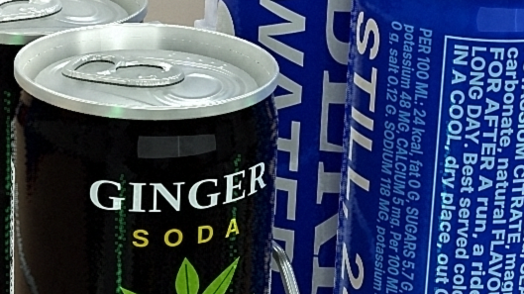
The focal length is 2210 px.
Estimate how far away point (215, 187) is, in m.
0.415
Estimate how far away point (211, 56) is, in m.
0.450
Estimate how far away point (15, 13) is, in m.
0.464
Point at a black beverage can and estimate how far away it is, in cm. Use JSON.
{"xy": [179, 257], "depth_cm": 41.6}
